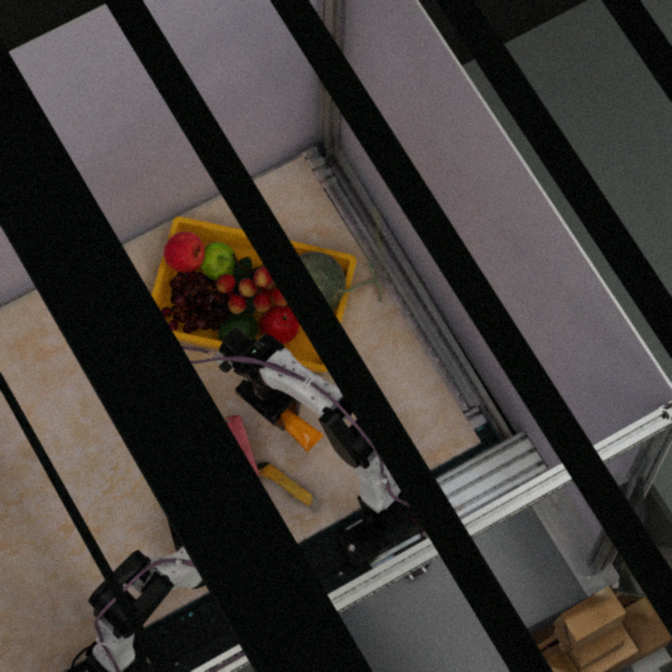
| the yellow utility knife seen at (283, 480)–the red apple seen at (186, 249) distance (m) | 0.49 |
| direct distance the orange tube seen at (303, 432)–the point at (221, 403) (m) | 0.21 |
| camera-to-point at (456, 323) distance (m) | 4.66 |
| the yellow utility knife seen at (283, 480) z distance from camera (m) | 4.53 |
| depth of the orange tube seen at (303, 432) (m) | 4.47 |
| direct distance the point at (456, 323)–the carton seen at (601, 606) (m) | 0.72 |
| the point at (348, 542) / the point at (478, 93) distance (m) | 1.06 |
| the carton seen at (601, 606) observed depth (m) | 4.21 |
